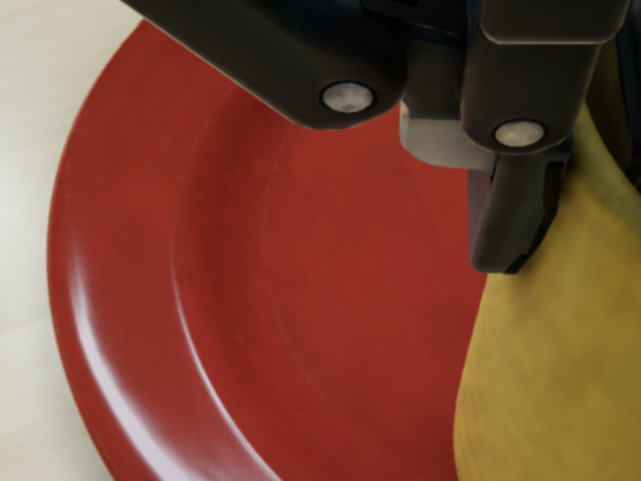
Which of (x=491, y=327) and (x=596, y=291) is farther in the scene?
(x=491, y=327)

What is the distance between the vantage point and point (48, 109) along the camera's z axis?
13.07 inches

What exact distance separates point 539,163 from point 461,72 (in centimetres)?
1.8

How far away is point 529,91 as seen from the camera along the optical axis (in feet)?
0.38

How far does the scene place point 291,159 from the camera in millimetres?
316

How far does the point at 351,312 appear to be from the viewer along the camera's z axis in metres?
0.29

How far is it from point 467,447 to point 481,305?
25 millimetres

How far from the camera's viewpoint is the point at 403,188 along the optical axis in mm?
312

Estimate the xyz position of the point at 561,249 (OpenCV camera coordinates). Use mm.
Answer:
(30, 1, 148)

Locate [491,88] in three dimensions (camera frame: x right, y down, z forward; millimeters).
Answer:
(16, -15, 116)

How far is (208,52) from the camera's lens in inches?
4.36

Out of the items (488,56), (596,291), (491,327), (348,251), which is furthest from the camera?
(348,251)

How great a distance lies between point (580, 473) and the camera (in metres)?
0.17

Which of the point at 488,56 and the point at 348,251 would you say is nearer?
the point at 488,56

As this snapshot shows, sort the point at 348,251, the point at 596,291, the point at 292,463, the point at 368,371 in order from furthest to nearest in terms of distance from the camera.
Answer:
1. the point at 348,251
2. the point at 368,371
3. the point at 292,463
4. the point at 596,291

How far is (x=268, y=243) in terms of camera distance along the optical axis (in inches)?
11.75

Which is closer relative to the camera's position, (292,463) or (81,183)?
(292,463)

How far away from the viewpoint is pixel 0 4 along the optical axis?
35.7cm

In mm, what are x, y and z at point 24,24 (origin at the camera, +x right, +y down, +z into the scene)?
(-88, -64, 352)

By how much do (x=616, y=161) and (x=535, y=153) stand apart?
0.01 m

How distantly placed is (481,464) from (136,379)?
0.295ft

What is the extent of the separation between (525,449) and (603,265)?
1.83 inches

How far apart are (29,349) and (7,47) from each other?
105 mm
